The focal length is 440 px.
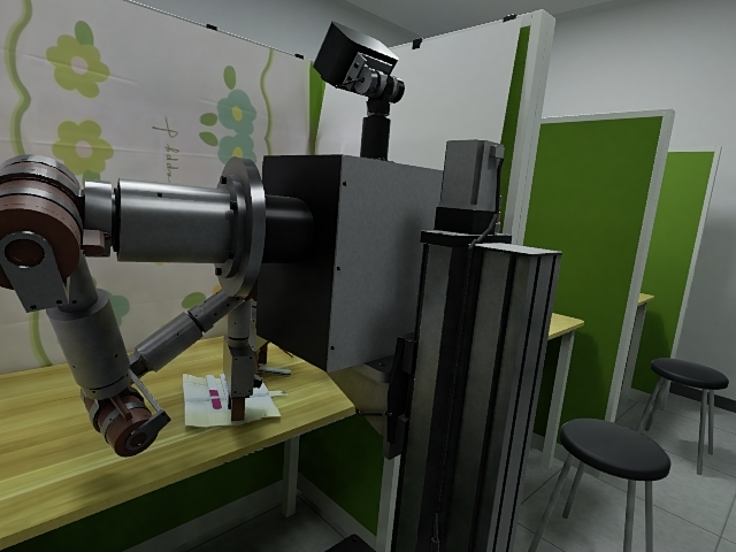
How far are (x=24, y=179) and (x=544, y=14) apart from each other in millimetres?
1073

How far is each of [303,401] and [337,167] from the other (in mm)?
672

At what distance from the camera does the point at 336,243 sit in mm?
546

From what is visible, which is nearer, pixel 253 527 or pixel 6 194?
pixel 6 194

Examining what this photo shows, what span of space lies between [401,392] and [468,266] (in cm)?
18.9

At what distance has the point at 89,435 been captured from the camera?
0.826 meters

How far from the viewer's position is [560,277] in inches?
86.76

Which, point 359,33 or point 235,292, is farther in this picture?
point 359,33

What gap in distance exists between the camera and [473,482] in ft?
1.801

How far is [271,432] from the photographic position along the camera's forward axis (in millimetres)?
896

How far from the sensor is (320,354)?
583 millimetres

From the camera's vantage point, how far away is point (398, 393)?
577 millimetres

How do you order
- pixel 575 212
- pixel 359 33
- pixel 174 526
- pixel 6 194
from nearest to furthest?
pixel 6 194 < pixel 359 33 < pixel 174 526 < pixel 575 212

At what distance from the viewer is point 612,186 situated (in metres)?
2.017

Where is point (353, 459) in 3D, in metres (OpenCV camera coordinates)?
(-0.053, 0.655, 1.584)

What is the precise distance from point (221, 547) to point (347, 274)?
1.415 m

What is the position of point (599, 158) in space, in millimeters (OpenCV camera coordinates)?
(1044, -532, 2045)
